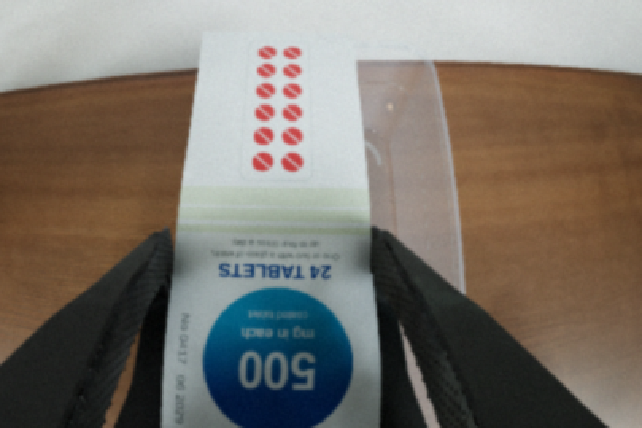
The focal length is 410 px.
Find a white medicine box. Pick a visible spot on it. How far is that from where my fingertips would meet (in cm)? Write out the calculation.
Where the fingertips would meet: pixel (270, 250), depth ≈ 10.3 cm
White medicine box: pixel (278, 288), depth ≈ 8.9 cm
Ahead = object depth - fingertip depth = 8.9 - 10.3 = -1.4 cm
Right of the fingertips ≈ 0.2 cm
Down from the fingertips ≈ 0.6 cm
Straight-line distance = sqrt(ahead^2 + right^2 + down^2) = sqrt((-1.4)^2 + 0.2^2 + 0.6^2) = 1.5 cm
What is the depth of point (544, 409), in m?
0.036
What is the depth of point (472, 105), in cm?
30.9
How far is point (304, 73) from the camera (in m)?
0.121
